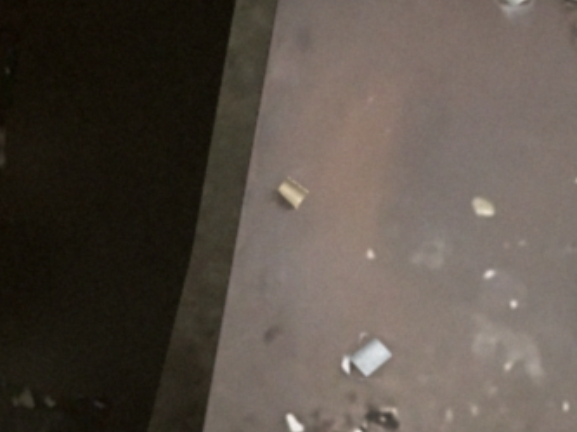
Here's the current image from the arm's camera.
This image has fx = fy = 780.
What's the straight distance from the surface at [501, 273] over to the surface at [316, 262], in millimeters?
That's roughly 89 millimeters.
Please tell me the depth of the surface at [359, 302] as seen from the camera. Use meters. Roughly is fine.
The depth is 0.38 meters.
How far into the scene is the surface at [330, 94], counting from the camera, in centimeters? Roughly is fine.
Looks like 38 centimeters.
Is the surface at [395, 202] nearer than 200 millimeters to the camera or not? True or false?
false
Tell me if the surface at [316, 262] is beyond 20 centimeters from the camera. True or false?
true
